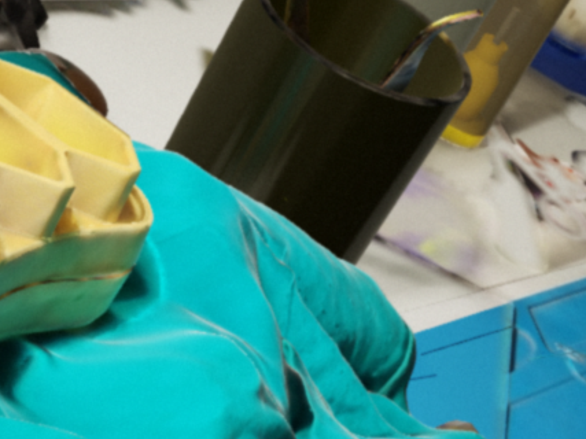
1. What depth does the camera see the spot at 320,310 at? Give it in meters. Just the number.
0.366
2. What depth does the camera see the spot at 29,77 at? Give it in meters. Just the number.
0.296
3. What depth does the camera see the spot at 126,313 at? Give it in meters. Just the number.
0.302
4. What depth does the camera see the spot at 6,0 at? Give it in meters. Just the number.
0.581
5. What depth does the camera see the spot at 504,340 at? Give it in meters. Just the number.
0.596
